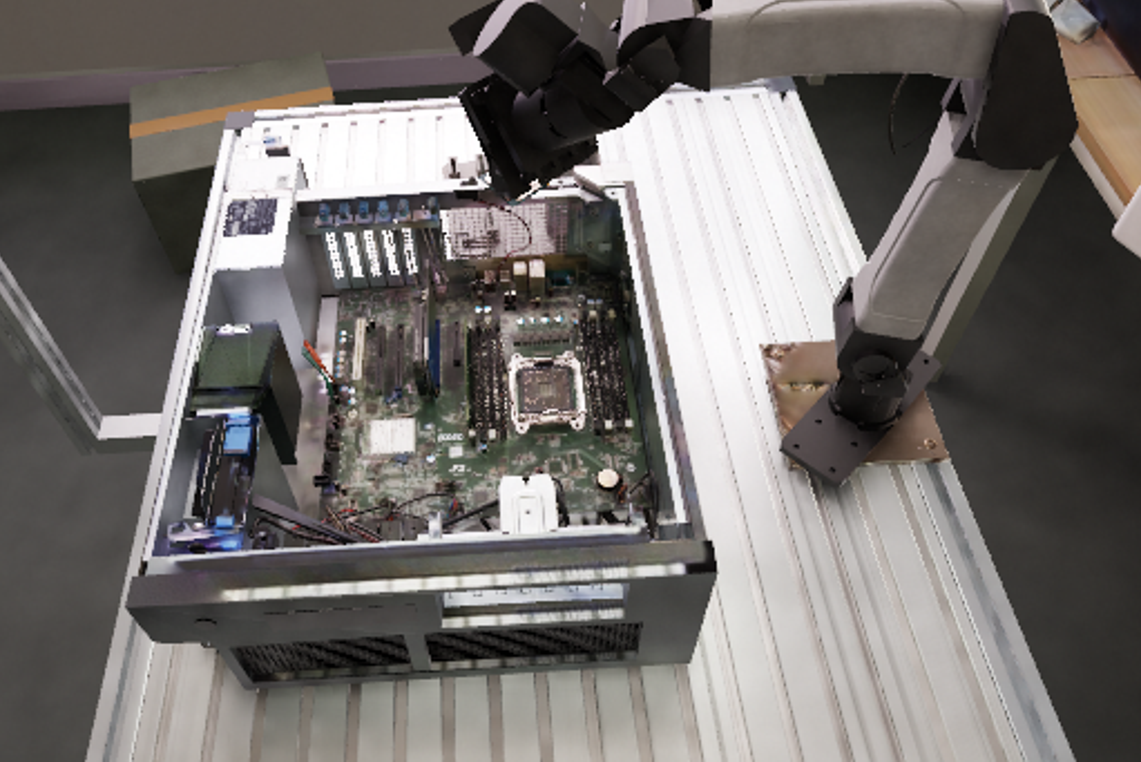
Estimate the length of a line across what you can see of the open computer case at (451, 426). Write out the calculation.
Physical span ~ 42.7 cm
Opposite edges: (176, 405), (687, 444)
Span in pixels = sqrt((687 - 176)**2 + (444 - 405)**2) = 512 px
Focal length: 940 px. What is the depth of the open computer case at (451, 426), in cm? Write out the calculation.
Distance from the camera = focal length * physical span / span in pixels = 940 * 42.7 / 512 = 78.4 cm
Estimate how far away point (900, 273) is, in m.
0.780
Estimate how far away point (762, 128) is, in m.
1.268
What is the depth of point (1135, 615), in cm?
166.2
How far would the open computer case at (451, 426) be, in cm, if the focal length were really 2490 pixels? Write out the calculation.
Distance from the camera = focal length * physical span / span in pixels = 2490 * 42.7 / 512 = 207.7 cm
